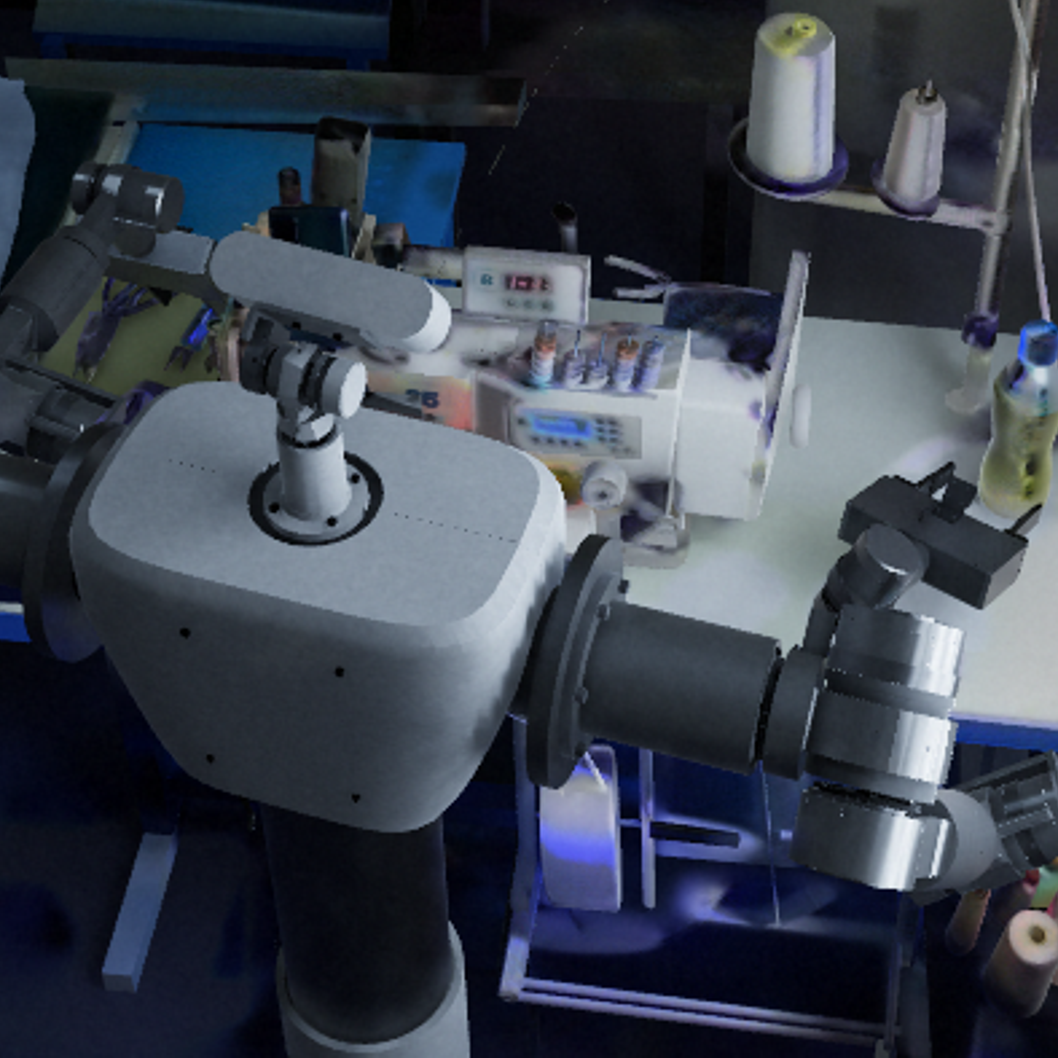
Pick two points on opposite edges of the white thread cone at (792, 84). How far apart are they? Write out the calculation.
Real size: about 18.1 cm
Edges: (788, 182), (795, 13)
Apparent size = sqrt((795 - 788)^2 + (182 - 13)^2) = 169 px
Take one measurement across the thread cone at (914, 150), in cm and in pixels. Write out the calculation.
Real size: about 12.2 cm
Edges: (910, 200), (919, 89)
Apparent size = sqrt((919 - 910)^2 + (200 - 89)^2) = 111 px
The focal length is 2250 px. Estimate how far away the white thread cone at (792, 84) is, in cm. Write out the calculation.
Depth = focal length * real size / apparent size = 2250 * 18.1 / 169 = 241.0 cm
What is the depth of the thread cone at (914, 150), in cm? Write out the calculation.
Depth = focal length * real size / apparent size = 2250 * 12.2 / 111 = 247.3 cm
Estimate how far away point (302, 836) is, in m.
1.671
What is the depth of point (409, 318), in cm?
142.1
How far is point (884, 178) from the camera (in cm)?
239.3
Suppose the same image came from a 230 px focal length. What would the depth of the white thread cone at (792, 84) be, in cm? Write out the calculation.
Depth = focal length * real size / apparent size = 230 * 18.1 / 169 = 24.6 cm
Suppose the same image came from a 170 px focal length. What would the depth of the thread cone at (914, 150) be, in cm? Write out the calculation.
Depth = focal length * real size / apparent size = 170 * 12.2 / 111 = 18.7 cm
